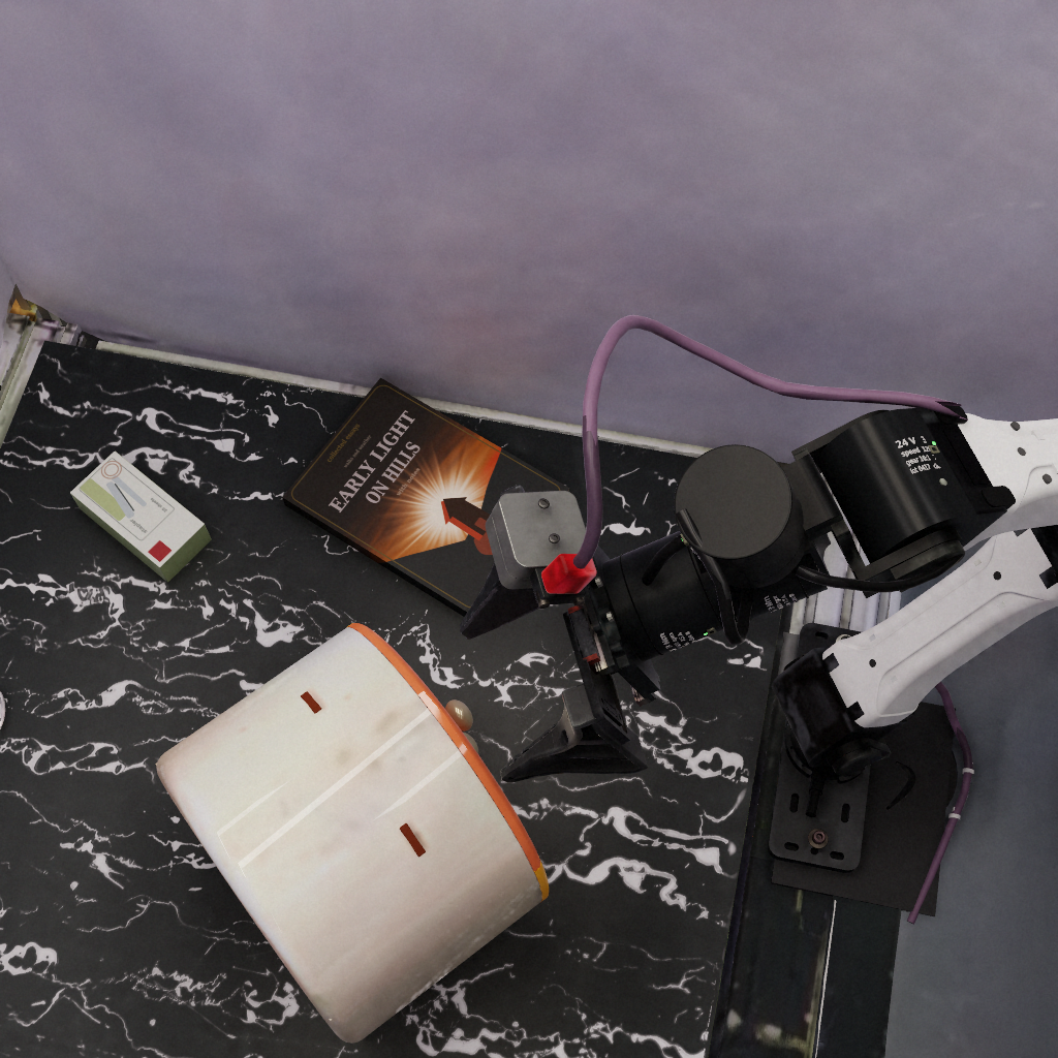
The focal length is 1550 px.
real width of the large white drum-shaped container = 17.5 cm
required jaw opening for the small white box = 6.0 cm
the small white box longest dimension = 11.6 cm
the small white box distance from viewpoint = 131.3 cm
